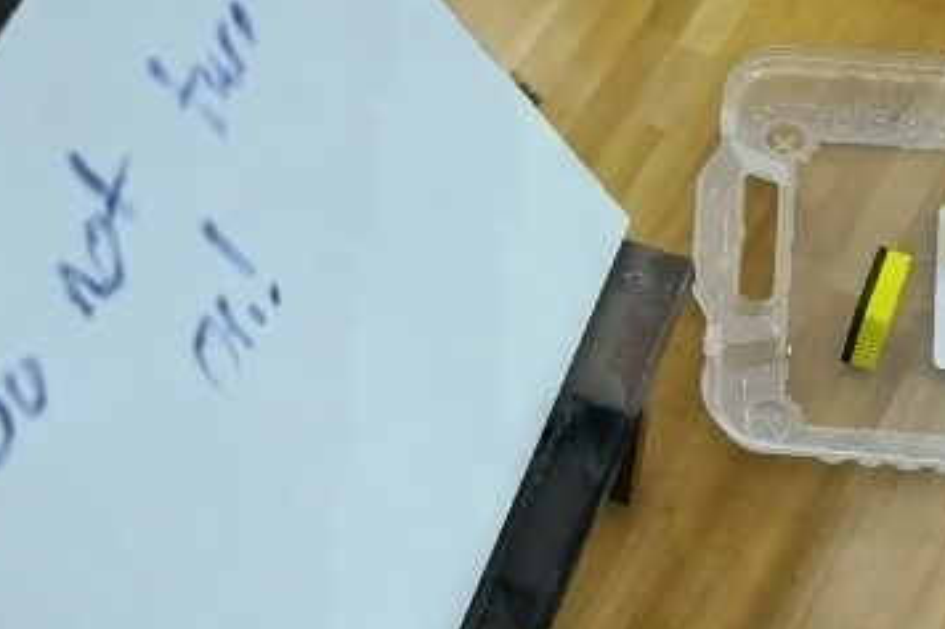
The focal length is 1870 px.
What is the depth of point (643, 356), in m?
0.861
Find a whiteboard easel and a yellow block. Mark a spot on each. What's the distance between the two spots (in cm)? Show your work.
Whiteboard easel: at (346, 298), depth ≈ 76.4 cm
Yellow block: at (885, 303), depth ≈ 103.3 cm
Difference in the image plane ≈ 29.8 cm
Depth difference = 103.3 − 76.4 = 26.9 cm
Distance = √(difference in the image plane² + depth difference²) = √(29.8² + 26.9²) = 40.1 cm
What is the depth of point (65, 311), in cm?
67.0
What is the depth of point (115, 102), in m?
0.692
